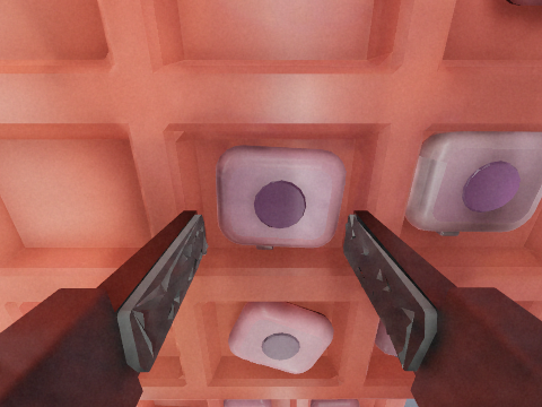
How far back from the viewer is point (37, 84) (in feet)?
0.206

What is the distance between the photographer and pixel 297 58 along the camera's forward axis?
0.070m

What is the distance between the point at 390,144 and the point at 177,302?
0.244 ft

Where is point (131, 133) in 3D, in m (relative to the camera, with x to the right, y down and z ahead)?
(-0.043, -0.021, 0.068)

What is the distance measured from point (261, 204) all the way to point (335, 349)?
0.295 ft

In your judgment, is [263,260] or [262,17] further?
[263,260]

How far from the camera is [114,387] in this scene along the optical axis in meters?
0.034

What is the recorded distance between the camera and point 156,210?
0.077m

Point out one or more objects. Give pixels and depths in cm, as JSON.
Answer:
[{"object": "rounded square block", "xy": [251, 213], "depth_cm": 7.8}]

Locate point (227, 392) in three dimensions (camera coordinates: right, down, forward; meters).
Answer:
(-0.023, 0.099, 0.114)

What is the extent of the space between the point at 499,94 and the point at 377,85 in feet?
0.118

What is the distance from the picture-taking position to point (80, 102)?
6.4 centimetres

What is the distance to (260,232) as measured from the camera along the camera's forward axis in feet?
0.264

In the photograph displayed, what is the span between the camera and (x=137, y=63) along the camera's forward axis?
61mm

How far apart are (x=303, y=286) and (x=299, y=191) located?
0.041 m

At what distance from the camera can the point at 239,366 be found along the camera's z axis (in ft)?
0.384

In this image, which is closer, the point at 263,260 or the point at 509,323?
the point at 509,323
